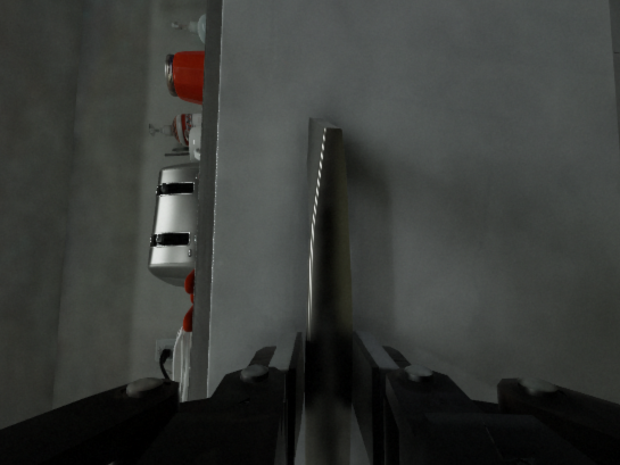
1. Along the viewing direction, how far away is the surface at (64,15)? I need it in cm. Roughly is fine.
84 cm
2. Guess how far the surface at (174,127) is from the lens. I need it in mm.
820 mm
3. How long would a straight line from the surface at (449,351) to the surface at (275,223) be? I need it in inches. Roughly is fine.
4 in
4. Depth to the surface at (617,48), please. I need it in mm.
427 mm
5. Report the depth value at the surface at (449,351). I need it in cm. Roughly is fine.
12 cm
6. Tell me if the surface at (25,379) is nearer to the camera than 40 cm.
no
